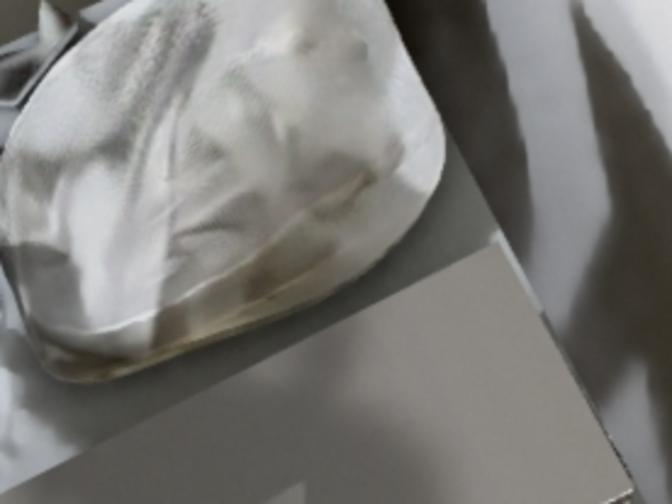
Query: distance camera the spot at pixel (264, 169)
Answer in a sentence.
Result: The distance from the camera to the spot at pixel (264, 169) is 98.2 cm.
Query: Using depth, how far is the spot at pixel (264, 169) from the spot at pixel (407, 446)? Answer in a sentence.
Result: The real-world distance between the spot at pixel (264, 169) and the spot at pixel (407, 446) is approximately 18.0 cm.
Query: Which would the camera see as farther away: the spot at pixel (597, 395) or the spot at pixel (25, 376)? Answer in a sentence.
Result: Of the spot at pixel (597, 395) and the spot at pixel (25, 376), the one with the larger depth is the spot at pixel (597, 395).
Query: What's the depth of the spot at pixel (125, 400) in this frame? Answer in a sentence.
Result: From where the picture was taken, the spot at pixel (125, 400) is about 101.2 cm away.
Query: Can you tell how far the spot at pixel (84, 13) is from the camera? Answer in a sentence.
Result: The spot at pixel (84, 13) has a depth from the camera of 107.3 cm.
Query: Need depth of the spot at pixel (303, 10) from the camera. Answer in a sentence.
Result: The spot at pixel (303, 10) appears at a camera distance of 102.0 cm.
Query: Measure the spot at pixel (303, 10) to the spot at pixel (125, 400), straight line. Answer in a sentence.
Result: Taking depth into account, the spot at pixel (303, 10) and the spot at pixel (125, 400) are 24.3 cm apart.
